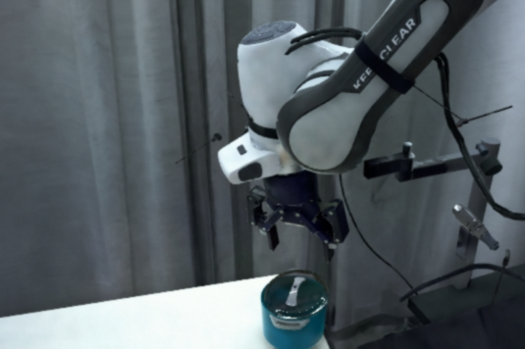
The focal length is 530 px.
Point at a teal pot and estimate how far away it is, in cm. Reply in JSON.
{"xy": [297, 332], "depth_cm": 86.3}
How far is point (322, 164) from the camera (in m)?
0.540
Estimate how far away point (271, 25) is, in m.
0.622
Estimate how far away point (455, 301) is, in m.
0.998
